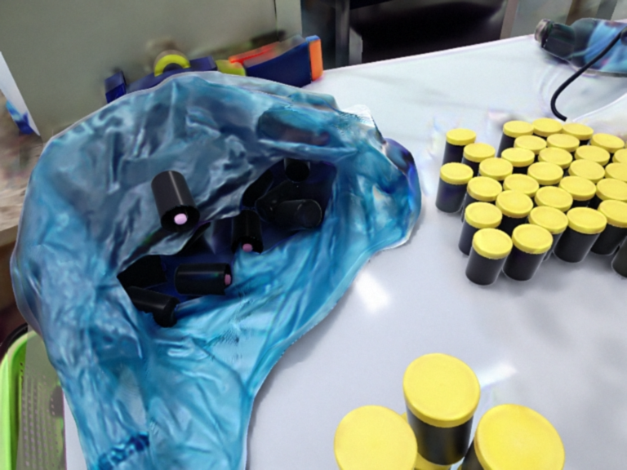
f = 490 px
1. How far back is the spot at pixel <583, 95> relative to the spot at pixel <263, 210>, as seen by the camera in cm? Number only.
21
2. Which has the lower depth value, the capped tube seen at <449, 410> or the spot at pixel <485, 369>?
capped tube seen at <449, 410>
3. For this image, is the spot at pixel <65, 223> less than 16 cm away from the camera?
no
4. Can you tell how far the spot at pixel <204, 254> is from the camera in cm? Number only.
48
5. What is the depth value of the spot at pixel <541, 45> in cm? Number only.
80
